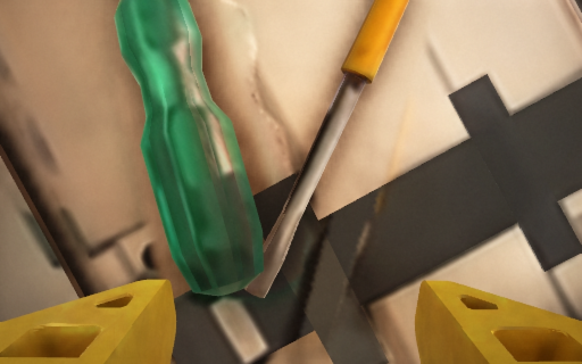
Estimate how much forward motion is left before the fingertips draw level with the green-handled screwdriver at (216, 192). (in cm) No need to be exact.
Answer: 3 centimeters
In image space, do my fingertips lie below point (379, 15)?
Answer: Yes
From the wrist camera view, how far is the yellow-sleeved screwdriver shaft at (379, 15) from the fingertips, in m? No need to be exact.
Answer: 0.09 meters
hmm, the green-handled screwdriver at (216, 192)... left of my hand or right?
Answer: Left
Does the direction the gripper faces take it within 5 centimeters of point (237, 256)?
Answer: Yes
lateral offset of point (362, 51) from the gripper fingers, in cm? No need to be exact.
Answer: 2 centimeters to the right
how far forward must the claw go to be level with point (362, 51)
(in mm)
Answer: 69 millimeters
